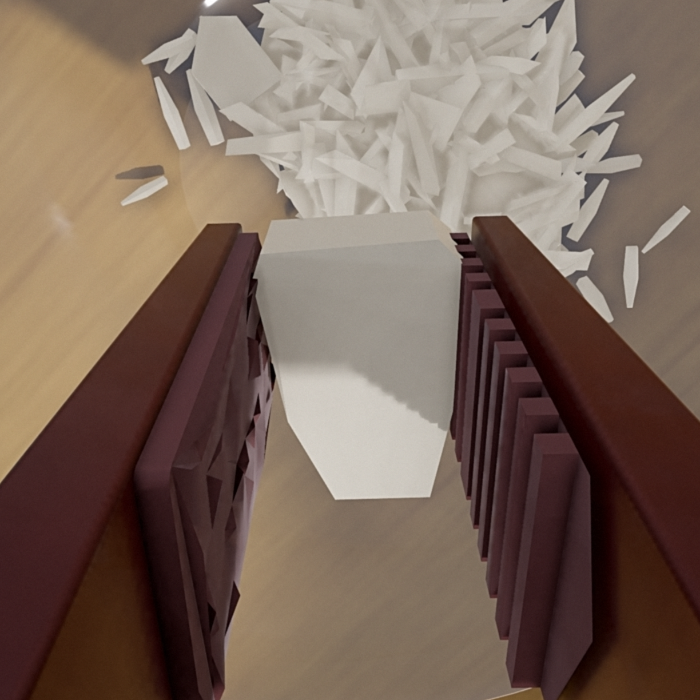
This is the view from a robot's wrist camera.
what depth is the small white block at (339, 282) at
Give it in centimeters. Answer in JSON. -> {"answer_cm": 6.6}
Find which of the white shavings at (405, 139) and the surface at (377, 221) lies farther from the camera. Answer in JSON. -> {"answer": "white shavings at (405, 139)"}
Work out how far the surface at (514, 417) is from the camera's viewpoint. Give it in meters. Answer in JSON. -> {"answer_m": 0.046}
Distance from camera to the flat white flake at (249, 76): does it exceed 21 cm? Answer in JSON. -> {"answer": false}
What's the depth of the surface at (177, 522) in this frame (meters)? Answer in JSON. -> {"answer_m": 0.038}
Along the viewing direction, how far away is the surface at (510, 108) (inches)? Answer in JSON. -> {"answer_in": 5.7}
